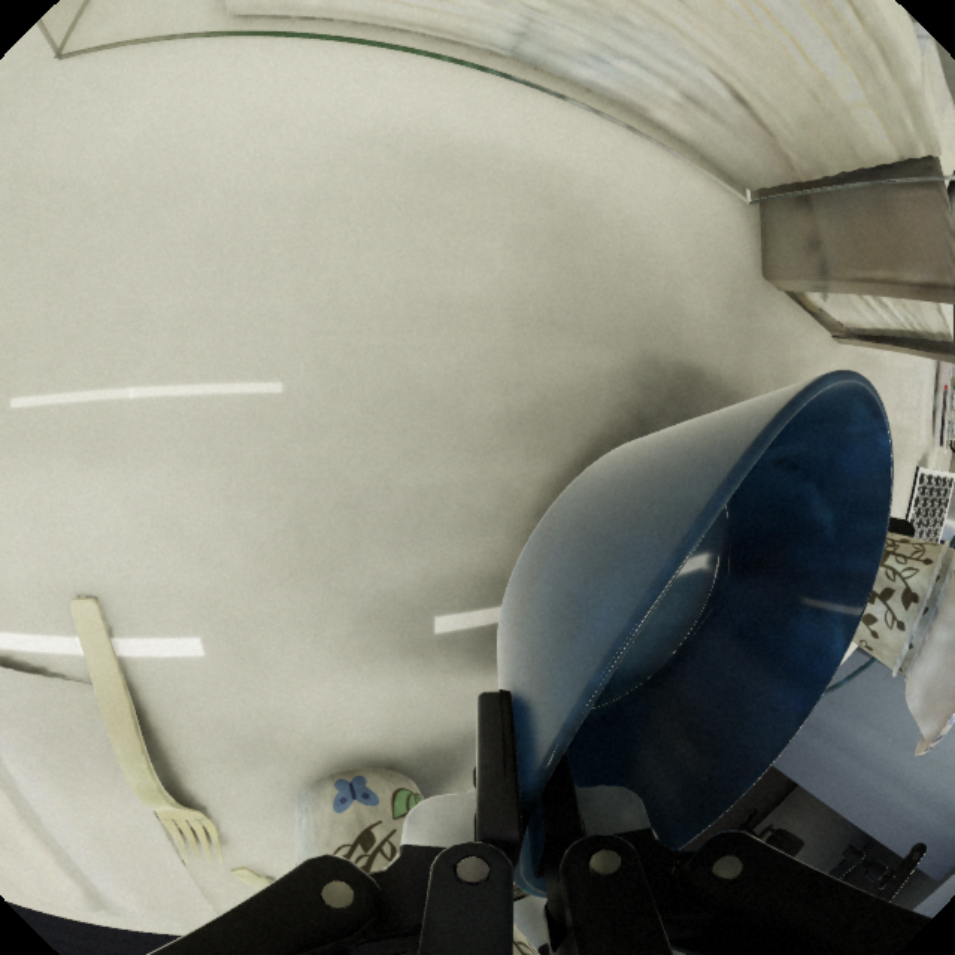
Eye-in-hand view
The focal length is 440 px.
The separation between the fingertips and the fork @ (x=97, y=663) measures 135 mm.
